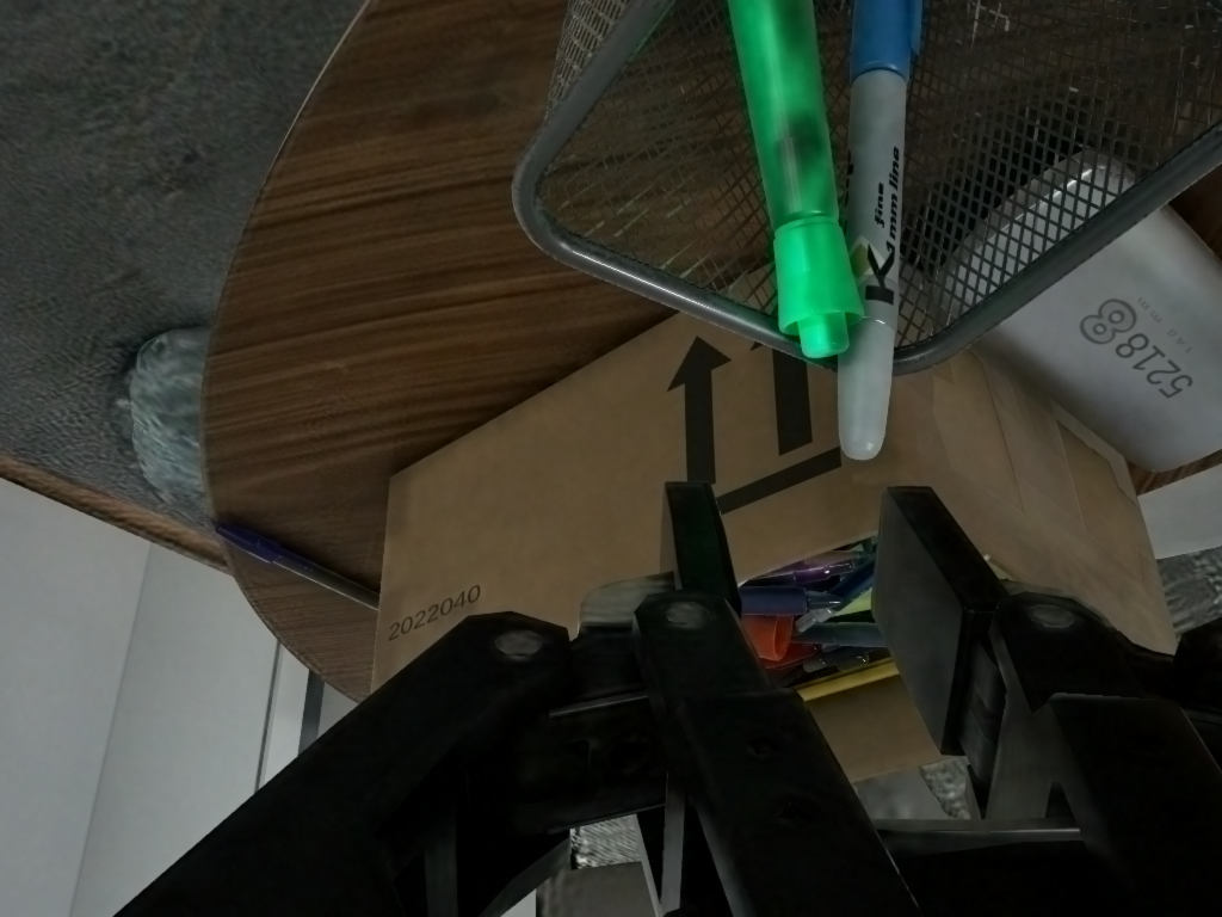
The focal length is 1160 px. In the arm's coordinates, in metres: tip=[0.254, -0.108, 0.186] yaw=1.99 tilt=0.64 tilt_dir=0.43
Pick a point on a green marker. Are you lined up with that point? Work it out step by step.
Green marker: pixel (765, 47)
Going straight down, the gripper lands at: (734, 38)
Gap right in the image ≈ 0.006 m
Gap up in the image ≈ 0.005 m
Image right, in the arm's axes = (cos(yaw), sin(yaw)) = (cos(1.99), sin(1.99)) = (-0.407, 0.913)
Image up, in the arm's axes = (-sin(yaw), cos(yaw)) = (-0.913, -0.407)
Move = gap right × image right + gap up × image up = 0.006 × (-0.407, 0.913) + 0.005 × (-0.913, -0.407) = (-0.007, 0.003) m
Goal = tip + move = (0.254, -0.108) + (-0.007, 0.003) = (0.247, -0.105) m
Distance to move = √((-0.007)² + 0.003²) = 0.008 m
Lined up (within 0.02 m)? 0.008 < 0.02, so yes
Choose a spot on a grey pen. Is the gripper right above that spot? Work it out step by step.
Grey pen: pixel (869, 373)
Going straight down, the gripper lands at: (734, 38)
Gap right in the image ≈ 0.025 m
Gap up in the image ≈ -0.027 m
Image right, in the arm's axes = (cos(yaw), sin(yaw)) = (cos(1.99), sin(1.99)) = (-0.407, 0.913)
Image up, in the arm's axes = (-sin(yaw), cos(yaw)) = (-0.913, -0.407)
Move = gap right × image right + gap up × image up = 0.025 × (-0.407, 0.913) + (-0.027) × (-0.913, -0.407) = (0.014, 0.034) m
Goal = tip + move = (0.254, -0.108) + (0.014, 0.034) = (0.268, -0.074) m
Distance to move = √(0.014² + 0.034²) = 0.037 m
Lined up (within 0.02 m)? 0.037 ≥ 0.02, so no
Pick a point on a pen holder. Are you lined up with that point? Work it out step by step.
Pen holder: pixel (1117, 220)
Going straight down, the gripper lands at: (734, 38)
Gap right in the image ≈ 0.063 m
Gap up in the image ≈ 0.006 m, ignoring height (the point only appears below the landing spot because of the viewpoint)
Image right, in the arm's axes = (cos(yaw), sin(yaw)) = (cos(1.99), sin(1.99)) = (-0.407, 0.913)
Image up, in the arm's axes = (-sin(yaw), cos(yaw)) = (-0.913, -0.407)
Move = gap right × image right + gap up × image up = 0.063 × (-0.407, 0.913) + 0.006 × (-0.913, -0.407) = (-0.031, 0.055) m
Goal = tip + move = (0.254, -0.108) + (-0.031, 0.055) = (0.223, -0.053) m
Distance to move = √((-0.031)² + 0.055²) = 0.063 m
Lined up (within 0.02 m)? 0.063 ≥ 0.02, so no
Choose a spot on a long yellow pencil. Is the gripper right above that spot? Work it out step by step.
Long yellow pencil: pixel (846, 677)
Going straight down, the gripper lands at: (734, 38)
Gap right in the image ≈ 0.088 m
Gap up in the image ≈ -0.317 m
Image right, in the arm's axes = (cos(yaw), sin(yaw)) = (cos(1.99), sin(1.99)) = (-0.407, 0.913)
Image up, in the arm's axes = (-sin(yaw), cos(yaw)) = (-0.913, -0.407)
Move = gap right × image right + gap up × image up = 0.088 × (-0.407, 0.913) + (-0.317) × (-0.913, -0.407) = (0.254, 0.209) m
Goal = tip + move = (0.254, -0.108) + (0.254, 0.209) = (0.508, 0.101) m
Distance to move = √(0.254² + 0.209²) = 0.329 m
Lined up (within 0.02 m)? 0.329 ≥ 0.02, so no
